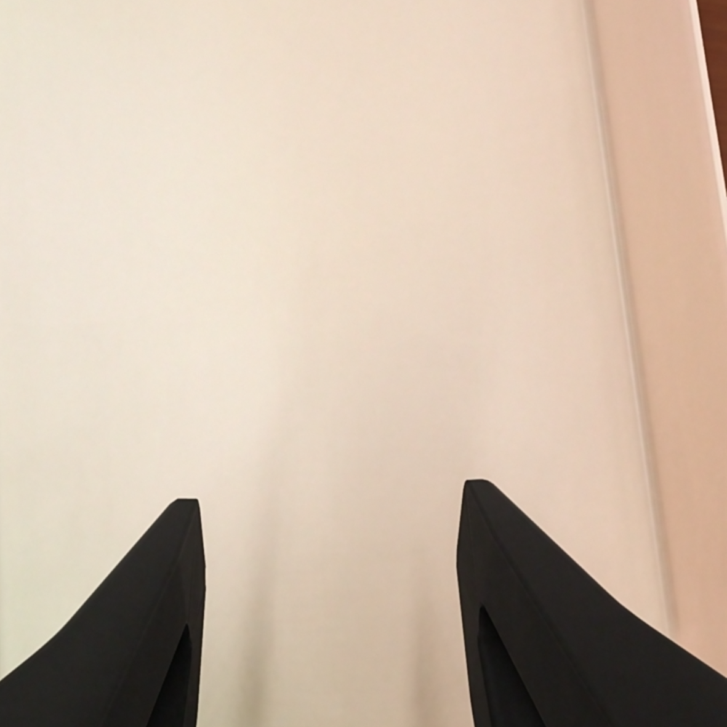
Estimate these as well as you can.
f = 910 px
Q: The surface at (626,532), left of the hand or right of it?
A: right
Q: What forward distance along the tool axis separates the fingertips from the surface at (529,293) (inches)? Roughly is fine.
A: 5 in
Q: how far to the surface at (489,40) from the fingertips
Give it in inches. Roughly is fine.
A: 7 in
Q: Relative to where the hand is now, is the surface at (529,293) left or right?
A: right
Q: In the approach direction, what's the distance between the fingertips and the surface at (626,532) (inches)? Roughly is fine.
A: 3 in
